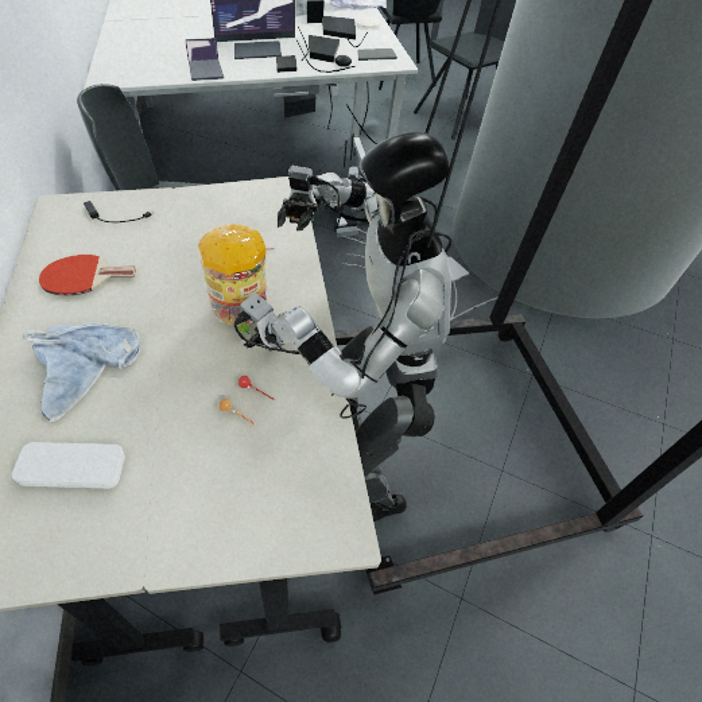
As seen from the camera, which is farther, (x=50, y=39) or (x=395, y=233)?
(x=50, y=39)

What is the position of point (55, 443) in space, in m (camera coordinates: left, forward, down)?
(0.584, 0.940, 0.184)

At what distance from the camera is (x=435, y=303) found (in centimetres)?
91.6

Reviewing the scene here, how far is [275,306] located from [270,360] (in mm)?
175

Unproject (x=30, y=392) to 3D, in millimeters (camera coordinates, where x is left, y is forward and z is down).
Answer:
(705, 1041, 92)

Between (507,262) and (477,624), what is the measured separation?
1.540 meters

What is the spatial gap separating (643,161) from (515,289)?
58.4 centimetres

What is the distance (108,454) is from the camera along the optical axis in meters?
0.938

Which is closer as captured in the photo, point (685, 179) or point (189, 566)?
point (189, 566)

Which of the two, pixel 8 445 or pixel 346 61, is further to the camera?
pixel 346 61

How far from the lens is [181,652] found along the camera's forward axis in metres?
1.439

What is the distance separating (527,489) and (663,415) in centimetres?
69.7

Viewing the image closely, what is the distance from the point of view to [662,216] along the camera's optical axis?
209.2 cm

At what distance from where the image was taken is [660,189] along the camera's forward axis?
6.576ft

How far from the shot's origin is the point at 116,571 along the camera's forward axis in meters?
0.830

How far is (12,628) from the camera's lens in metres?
1.112

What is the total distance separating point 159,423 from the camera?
102.4 cm
